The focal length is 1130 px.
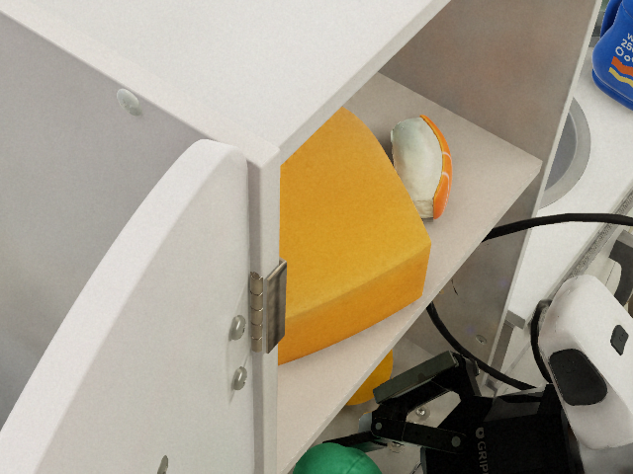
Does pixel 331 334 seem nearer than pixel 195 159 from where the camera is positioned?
No

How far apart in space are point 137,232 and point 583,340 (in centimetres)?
35.2

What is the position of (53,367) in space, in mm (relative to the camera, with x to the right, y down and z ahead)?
(-52, 26, 222)

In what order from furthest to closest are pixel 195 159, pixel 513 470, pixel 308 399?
pixel 513 470
pixel 308 399
pixel 195 159

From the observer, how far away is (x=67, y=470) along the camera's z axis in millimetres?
226

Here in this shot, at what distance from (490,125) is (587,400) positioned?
159 mm

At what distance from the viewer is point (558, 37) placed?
55.0 cm

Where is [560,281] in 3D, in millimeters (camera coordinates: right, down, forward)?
(170, 31, 792)

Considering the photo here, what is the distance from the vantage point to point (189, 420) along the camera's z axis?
324mm

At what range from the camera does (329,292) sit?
500 millimetres

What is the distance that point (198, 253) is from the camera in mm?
285

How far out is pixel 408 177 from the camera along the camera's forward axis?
1.880 ft

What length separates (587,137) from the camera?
833 millimetres

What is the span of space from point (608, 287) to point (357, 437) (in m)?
0.47

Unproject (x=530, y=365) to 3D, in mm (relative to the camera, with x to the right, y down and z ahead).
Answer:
(169, 102, 897)

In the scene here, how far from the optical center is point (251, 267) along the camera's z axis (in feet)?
1.16

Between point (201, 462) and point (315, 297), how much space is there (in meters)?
0.15

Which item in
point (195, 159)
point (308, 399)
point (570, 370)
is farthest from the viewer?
point (570, 370)

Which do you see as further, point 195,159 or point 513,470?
point 513,470

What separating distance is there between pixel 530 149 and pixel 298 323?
0.19m

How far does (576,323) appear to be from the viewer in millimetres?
560

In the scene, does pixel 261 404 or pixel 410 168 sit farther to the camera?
pixel 410 168

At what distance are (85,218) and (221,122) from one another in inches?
4.25
